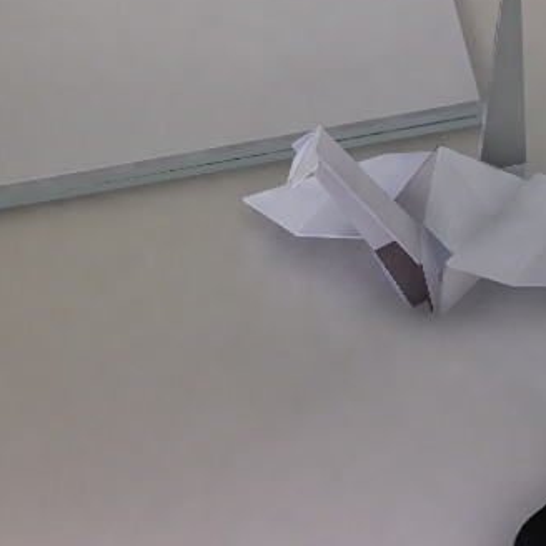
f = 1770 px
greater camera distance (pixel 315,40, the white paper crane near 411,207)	pixel 315,40
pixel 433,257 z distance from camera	24.9cm
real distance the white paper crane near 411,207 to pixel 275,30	8.3cm
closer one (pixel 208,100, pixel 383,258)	pixel 383,258
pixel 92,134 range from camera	29.3cm
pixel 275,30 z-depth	31.1cm
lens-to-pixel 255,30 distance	31.2cm
